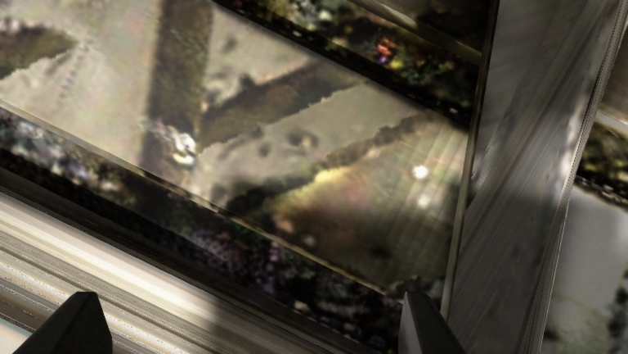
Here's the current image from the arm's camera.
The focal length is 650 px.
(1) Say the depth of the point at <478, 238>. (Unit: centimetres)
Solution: Around 14.8 cm.
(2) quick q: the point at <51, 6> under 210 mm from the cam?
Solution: Yep
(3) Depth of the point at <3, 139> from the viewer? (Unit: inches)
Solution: 6.7 in.
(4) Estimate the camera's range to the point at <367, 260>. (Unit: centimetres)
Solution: Depth: 15.5 cm.
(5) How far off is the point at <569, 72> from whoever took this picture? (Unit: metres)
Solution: The point at <569, 72> sits about 0.147 m away.
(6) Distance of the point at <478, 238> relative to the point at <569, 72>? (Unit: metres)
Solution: ~0.042 m
